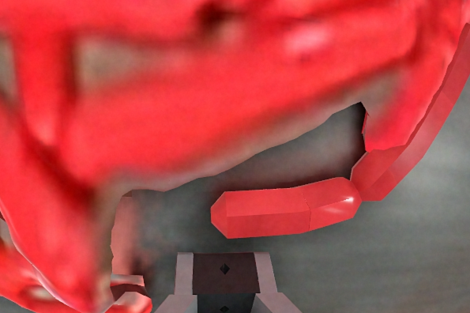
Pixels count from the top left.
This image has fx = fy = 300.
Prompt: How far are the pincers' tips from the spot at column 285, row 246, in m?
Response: approx. 0.025 m

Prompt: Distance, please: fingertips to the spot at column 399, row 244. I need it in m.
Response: approx. 0.078 m

